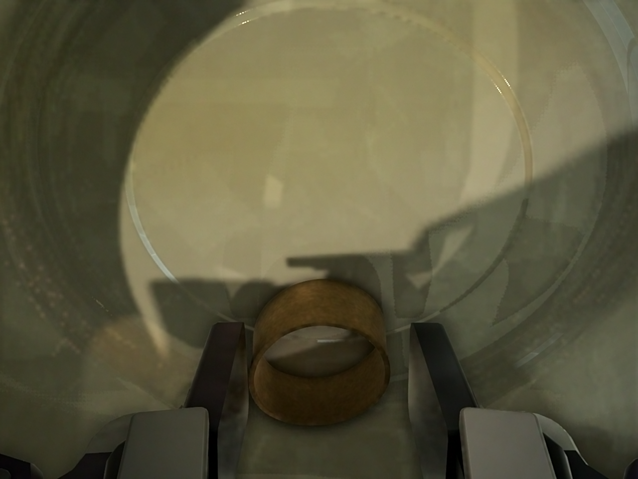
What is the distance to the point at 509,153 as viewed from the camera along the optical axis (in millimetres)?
112

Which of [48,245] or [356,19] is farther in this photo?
[48,245]

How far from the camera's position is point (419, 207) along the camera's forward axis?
118 mm

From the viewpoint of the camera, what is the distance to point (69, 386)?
123 millimetres

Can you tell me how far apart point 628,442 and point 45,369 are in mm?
105

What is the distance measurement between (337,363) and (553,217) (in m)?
0.057

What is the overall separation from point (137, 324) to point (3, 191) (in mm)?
40

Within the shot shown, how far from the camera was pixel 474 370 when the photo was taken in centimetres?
14.2

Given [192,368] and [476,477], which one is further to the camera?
[192,368]

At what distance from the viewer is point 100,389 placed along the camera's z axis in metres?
0.129

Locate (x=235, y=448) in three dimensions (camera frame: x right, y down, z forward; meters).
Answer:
(-0.015, 0.037, 0.113)

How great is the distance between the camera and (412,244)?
4.86 inches

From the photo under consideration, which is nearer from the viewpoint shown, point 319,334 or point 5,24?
point 5,24

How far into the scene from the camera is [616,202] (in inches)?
4.60

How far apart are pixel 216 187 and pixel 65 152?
27 millimetres

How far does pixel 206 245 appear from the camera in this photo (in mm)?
124

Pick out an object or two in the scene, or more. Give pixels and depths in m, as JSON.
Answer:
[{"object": "brown ring", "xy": [352, 309], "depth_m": 0.124}]

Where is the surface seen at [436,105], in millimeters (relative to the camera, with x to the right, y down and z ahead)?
(20, -22, 106)
